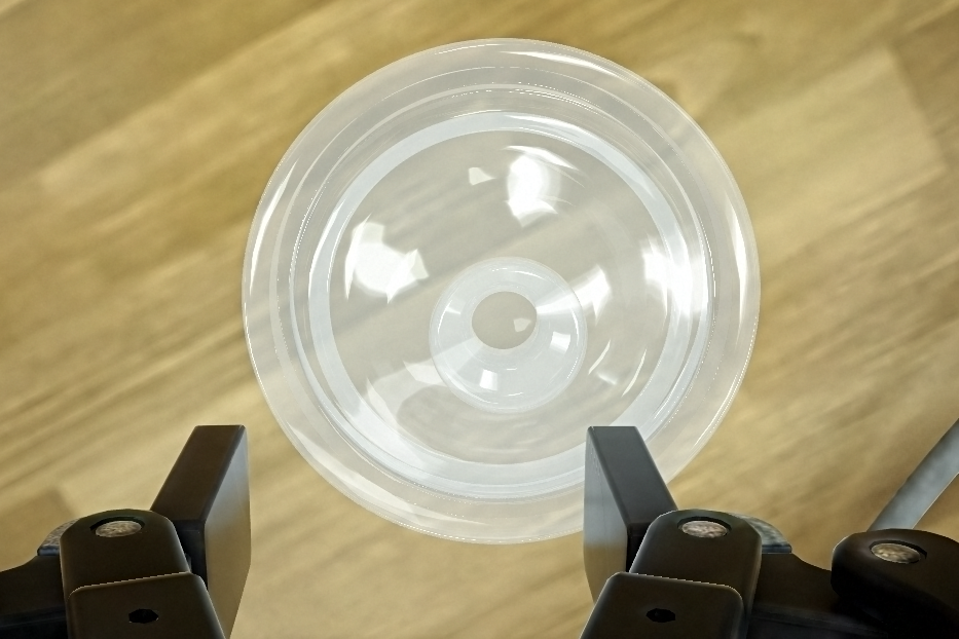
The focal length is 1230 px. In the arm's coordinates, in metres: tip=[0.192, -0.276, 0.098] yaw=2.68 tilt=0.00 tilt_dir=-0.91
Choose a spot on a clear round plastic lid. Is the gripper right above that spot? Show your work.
Clear round plastic lid: pixel (430, 286)
Spot straight below the gripper: (421, 398)
Error right in the picture ≈ 0.001 m
Error up in the picture ≈ 0.021 m
Picture right, in the arm's axes = (cos(yaw), sin(yaw)) = (cos(2.68), sin(2.68)) = (-0.895, 0.445)
Picture up, in the arm's axes = (-sin(yaw), cos(yaw)) = (-0.445, -0.895)
Move = error right × picture right + error up × picture up = 0.001 × (-0.895, 0.445) + 0.021 × (-0.445, -0.895) = (-0.010, -0.018) m
Target = tip + move = (0.192, -0.276) + (-0.010, -0.018) = (0.182, -0.294) m
Length of the move = √((-0.010)² + (-0.018)²) = 0.021 m
Lined up (within 0.02 m)? 0.021 ≥ 0.02, so no
